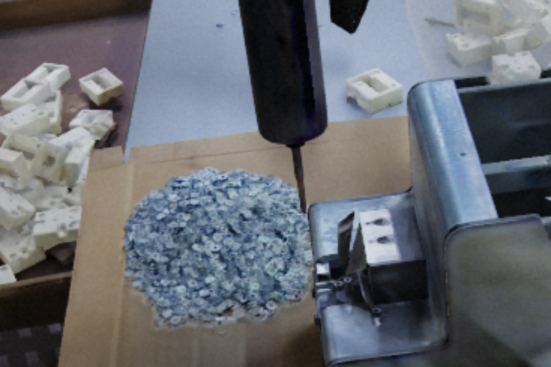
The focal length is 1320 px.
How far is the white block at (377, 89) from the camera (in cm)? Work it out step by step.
True size ≈ 3.4 cm
Edge pixels: (353, 99), (397, 82)
Size in the image = √((397 - 353)² + (99 - 82)²) = 47 px
Distance = focal length × true size / size in the image = 1320 × 3.4 / 47 = 95.5 cm
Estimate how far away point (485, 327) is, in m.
0.581
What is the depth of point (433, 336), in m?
0.593
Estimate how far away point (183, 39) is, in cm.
104.6
